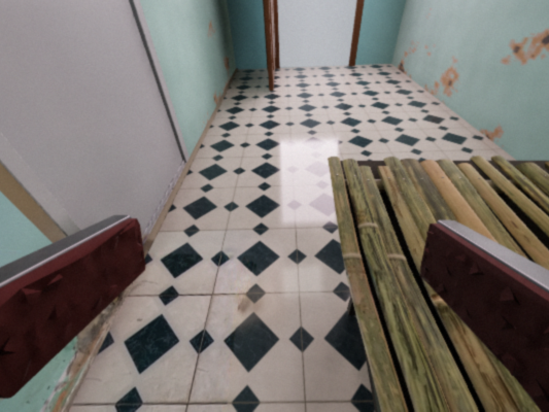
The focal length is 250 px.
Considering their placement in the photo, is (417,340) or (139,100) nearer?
(417,340)

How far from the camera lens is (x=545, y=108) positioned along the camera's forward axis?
47.51 inches

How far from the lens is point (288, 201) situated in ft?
4.01

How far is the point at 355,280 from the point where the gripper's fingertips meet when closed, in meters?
0.25

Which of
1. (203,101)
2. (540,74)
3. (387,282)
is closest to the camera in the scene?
(387,282)

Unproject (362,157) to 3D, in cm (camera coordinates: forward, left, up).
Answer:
(148.2, -52.6, 29.2)

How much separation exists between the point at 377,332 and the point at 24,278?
0.904 ft

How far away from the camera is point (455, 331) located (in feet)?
0.82

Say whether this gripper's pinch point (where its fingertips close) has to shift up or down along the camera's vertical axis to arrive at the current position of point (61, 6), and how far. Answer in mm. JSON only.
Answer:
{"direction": "up", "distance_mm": 557}

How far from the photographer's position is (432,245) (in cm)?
6.7

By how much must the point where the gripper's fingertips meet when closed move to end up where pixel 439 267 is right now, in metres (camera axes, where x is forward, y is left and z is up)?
(-0.011, -0.040, -0.004)

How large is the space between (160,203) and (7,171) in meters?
0.66

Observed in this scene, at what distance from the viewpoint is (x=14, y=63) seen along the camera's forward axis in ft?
1.94

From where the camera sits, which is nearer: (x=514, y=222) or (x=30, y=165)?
(x=514, y=222)

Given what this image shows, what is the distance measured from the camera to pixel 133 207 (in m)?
1.02

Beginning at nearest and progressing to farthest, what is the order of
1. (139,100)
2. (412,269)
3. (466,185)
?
(412,269), (466,185), (139,100)

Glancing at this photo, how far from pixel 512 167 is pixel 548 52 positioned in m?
1.36

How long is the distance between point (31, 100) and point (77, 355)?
2.198ft

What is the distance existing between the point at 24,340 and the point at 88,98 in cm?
98.8

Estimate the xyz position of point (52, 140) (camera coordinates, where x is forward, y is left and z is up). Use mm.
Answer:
(677, 572, 170)

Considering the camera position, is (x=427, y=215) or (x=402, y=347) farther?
(x=427, y=215)

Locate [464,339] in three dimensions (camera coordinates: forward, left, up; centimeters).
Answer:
(24.4, -18.9, -13.2)

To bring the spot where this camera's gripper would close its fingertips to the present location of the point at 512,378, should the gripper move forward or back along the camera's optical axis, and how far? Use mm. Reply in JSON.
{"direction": "forward", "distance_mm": 139}

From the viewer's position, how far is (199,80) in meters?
1.77

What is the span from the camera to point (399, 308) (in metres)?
0.26

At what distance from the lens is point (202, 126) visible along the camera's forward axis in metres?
1.81

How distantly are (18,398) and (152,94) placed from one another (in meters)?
1.11
